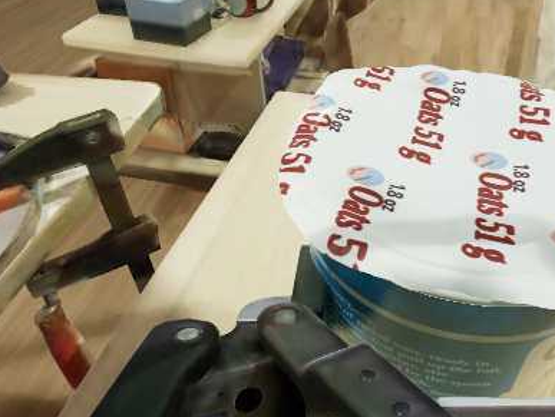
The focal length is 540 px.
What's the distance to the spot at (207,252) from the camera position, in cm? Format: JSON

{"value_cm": 31.9}

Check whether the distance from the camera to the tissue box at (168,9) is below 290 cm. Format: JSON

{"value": true}

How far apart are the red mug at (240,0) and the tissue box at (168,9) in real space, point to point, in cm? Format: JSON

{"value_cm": 22.0}

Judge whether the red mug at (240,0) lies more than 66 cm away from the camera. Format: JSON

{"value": true}

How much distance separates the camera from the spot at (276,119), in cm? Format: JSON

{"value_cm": 42.4}

